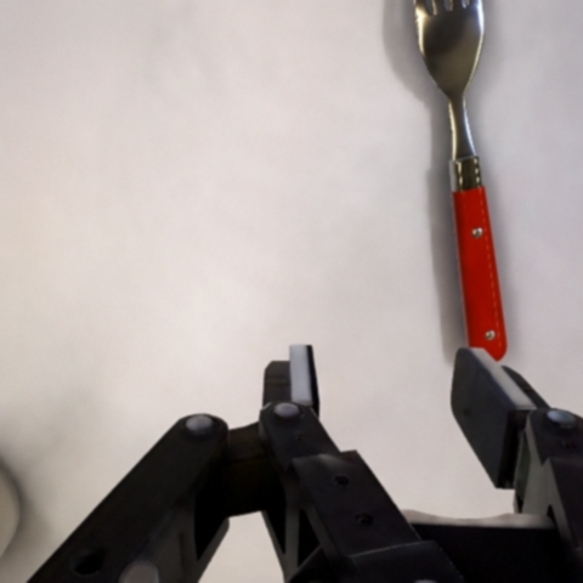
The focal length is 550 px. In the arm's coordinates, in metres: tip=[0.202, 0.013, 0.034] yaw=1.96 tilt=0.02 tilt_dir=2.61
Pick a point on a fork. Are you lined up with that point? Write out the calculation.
Fork: at (463, 35)
Where the gripper would land: (337, 274)
Offset right in the picture ~ 0.045 m
Offset up in the picture ~ 0.104 m
Picture right, in the arm's axes = (cos(yaw), sin(yaw)) = (cos(1.96), sin(1.96)) = (-0.379, 0.925)
Picture up, in the arm's axes = (-sin(yaw), cos(yaw)) = (-0.925, -0.379)
Move = offset right * picture right + offset up * picture up = 0.045 * (-0.379, 0.925) + 0.104 * (-0.925, -0.379) = (-0.113, 0.002) m
Target = tip + move = (0.202, 0.013) + (-0.113, 0.002) = (0.089, 0.015) m
Length of the move = sqrt((-0.113)**2 + 0.002**2) = 0.113 m
Lined up (within 0.02 m)? 0.113 >= 0.02, so no
